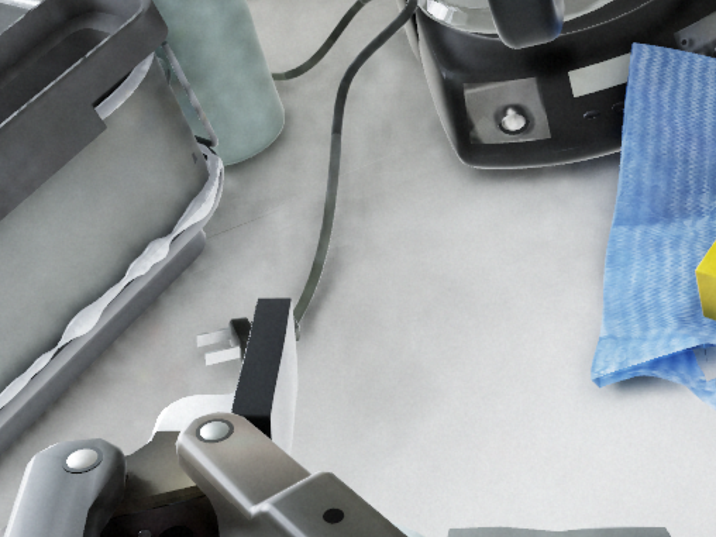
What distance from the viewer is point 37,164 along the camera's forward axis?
372 millimetres

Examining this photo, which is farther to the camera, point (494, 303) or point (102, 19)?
point (102, 19)

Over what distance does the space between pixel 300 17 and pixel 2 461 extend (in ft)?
1.107

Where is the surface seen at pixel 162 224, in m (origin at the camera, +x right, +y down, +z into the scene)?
(-0.090, -0.020, 0.436)

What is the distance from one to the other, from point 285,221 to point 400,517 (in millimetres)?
187

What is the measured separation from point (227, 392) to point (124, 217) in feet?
0.293

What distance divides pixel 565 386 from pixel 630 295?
4.7 cm

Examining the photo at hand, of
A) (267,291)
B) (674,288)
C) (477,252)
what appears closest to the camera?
(674,288)

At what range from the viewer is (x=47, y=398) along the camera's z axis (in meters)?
0.445

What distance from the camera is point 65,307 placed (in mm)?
412

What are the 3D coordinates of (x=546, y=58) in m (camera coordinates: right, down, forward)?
(0.085, -0.095, 0.420)

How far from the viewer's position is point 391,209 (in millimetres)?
458

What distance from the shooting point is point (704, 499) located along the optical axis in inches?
12.03

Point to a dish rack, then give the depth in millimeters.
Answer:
[34, 89], 424 millimeters

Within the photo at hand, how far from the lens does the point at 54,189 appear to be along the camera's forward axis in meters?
0.387

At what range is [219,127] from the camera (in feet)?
1.660

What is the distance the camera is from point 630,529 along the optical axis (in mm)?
128

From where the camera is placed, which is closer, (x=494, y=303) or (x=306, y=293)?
(x=494, y=303)
